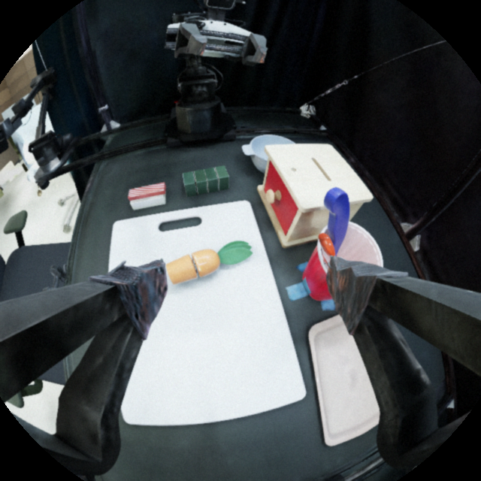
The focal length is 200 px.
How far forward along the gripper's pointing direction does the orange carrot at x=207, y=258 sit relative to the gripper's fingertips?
168 mm
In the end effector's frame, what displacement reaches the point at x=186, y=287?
left by 86 mm, down by 153 mm and forward by 159 mm
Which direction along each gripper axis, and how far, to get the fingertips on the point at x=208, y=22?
left by 50 mm, up by 255 mm and forward by 230 mm
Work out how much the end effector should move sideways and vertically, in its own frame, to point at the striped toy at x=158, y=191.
left by 159 mm and down by 34 mm
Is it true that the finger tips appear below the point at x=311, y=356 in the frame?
no
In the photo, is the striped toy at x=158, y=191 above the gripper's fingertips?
yes
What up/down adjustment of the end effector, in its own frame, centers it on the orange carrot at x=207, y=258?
down by 106 mm
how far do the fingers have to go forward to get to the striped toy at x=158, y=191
288 mm
